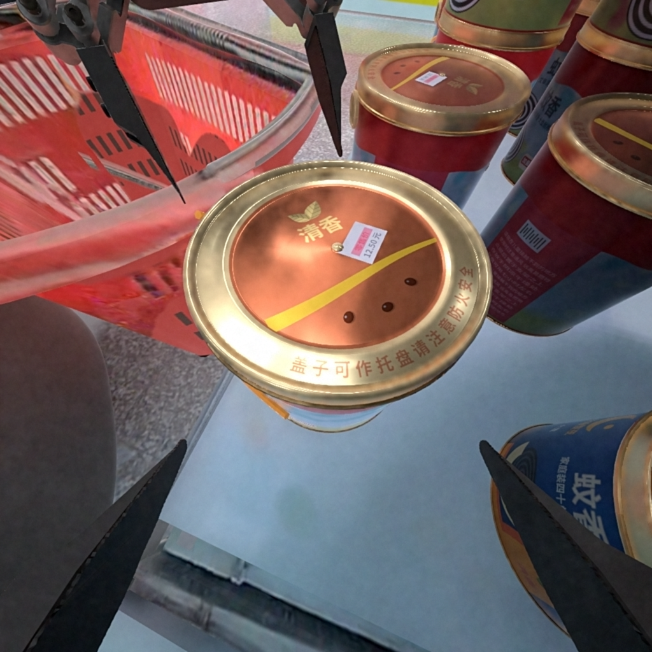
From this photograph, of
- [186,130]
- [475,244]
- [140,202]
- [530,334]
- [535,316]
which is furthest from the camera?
[186,130]

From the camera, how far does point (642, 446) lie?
11.3cm

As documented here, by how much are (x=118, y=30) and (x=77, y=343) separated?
34.9 centimetres

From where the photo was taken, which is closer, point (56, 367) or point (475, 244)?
point (475, 244)

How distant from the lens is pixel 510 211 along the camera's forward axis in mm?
207

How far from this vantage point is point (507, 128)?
0.633 feet

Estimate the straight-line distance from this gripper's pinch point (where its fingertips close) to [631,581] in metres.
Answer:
0.070

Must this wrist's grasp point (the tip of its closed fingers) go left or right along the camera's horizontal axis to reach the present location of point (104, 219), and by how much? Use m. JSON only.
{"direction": "left", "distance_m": 0.136}

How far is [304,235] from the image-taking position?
0.115m

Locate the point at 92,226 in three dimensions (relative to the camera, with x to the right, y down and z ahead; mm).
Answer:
(-139, -59, 147)

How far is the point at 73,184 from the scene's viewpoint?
1.492 feet

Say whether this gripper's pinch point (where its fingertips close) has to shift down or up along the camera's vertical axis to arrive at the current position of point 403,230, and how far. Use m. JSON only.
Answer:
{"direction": "up", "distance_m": 0.082}

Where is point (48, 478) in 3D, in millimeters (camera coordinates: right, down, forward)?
(-253, 139, 225)

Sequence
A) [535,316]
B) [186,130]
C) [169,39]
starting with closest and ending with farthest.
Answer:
1. [535,316]
2. [169,39]
3. [186,130]

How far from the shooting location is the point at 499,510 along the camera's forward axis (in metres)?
0.178

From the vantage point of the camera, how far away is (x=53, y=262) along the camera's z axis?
0.483 feet

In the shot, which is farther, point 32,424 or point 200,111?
point 200,111

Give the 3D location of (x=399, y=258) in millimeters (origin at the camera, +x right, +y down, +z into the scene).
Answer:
(33, -30, 110)

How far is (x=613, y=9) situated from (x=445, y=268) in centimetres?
37.4

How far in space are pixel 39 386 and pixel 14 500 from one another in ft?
0.332

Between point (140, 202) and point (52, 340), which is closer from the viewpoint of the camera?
point (140, 202)

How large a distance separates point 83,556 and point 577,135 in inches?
11.44

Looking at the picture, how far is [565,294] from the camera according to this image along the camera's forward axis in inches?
7.75

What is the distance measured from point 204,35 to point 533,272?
0.442 metres

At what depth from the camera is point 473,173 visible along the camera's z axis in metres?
0.210

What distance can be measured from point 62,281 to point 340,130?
198 millimetres

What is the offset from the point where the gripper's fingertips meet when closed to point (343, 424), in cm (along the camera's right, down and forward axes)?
(0.9, 2.9, 7.4)
